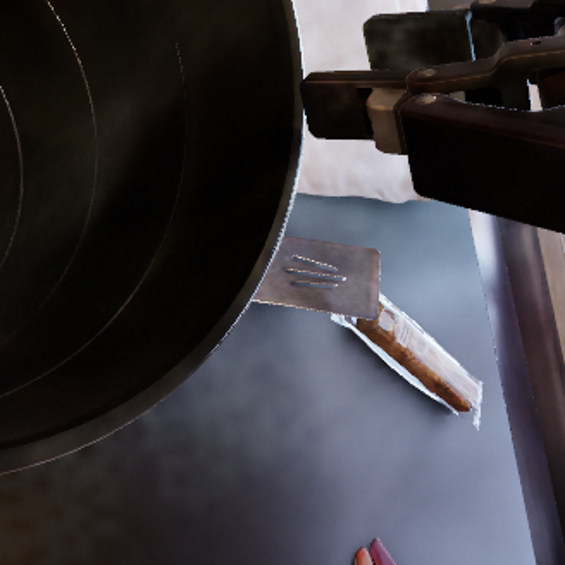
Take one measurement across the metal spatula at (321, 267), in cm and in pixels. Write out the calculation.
Physical span ≈ 5.2 cm
Edge pixels: (315, 311), (326, 241)
Span in the image = sqrt((326 - 315)^2 + (311 - 241)^2) = 71 px
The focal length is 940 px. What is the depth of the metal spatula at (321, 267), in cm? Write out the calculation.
Depth = focal length * physical span / span in the image = 940 * 5.2 / 71 = 68.8 cm
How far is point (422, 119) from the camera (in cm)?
24.5
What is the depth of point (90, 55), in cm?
43.4
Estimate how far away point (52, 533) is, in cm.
53.2
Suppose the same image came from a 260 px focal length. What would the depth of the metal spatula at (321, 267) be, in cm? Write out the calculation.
Depth = focal length * physical span / span in the image = 260 * 5.2 / 71 = 19.0 cm
